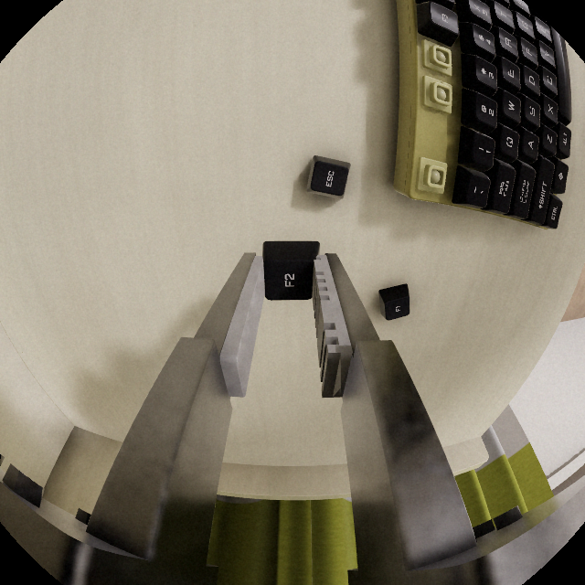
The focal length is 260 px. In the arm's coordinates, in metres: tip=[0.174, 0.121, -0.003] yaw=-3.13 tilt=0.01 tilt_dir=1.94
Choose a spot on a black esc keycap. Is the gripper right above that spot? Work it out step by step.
Black esc keycap: at (332, 179)
Where the gripper would land: (291, 227)
Error right in the picture ≈ 0.017 m
Error up in the picture ≈ 0.025 m
Picture right, in the arm's axes = (cos(yaw), sin(yaw)) = (cos(-3.13), sin(-3.13)) = (-1.000, -0.012)
Picture up, in the arm's axes = (-sin(yaw), cos(yaw)) = (0.012, -1.000)
Move = error right · picture right + error up · picture up = 0.017 · (-1.000, -0.012) + 0.025 · (0.012, -1.000) = (-0.017, -0.025) m
New position = tip + move = (0.174, 0.121) + (-0.017, -0.025) = (0.157, 0.096) m
Length of the move = √((-0.017)² + (-0.025)²) = 0.030 m
Lined up (within 0.02 m)? 0.030 ≥ 0.02, so no
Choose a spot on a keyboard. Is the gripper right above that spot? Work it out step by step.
Keyboard: at (468, 97)
Where the gripper would land: (291, 227)
Error right in the picture ≈ 0.075 m
Error up in the picture ≈ 0.072 m
Picture right, in the arm's axes = (cos(yaw), sin(yaw)) = (cos(-3.13), sin(-3.13)) = (-1.000, -0.012)
Picture up, in the arm's axes = (-sin(yaw), cos(yaw)) = (0.012, -1.000)
Move = error right · picture right + error up · picture up = 0.075 · (-1.000, -0.012) + 0.072 · (0.012, -1.000) = (-0.074, -0.073) m
New position = tip + move = (0.174, 0.121) + (-0.074, -0.073) = (0.100, 0.048) m
Length of the move = √((-0.074)² + (-0.073)²) = 0.104 m
Lined up (within 0.02 m)? 0.104 ≥ 0.02, so no
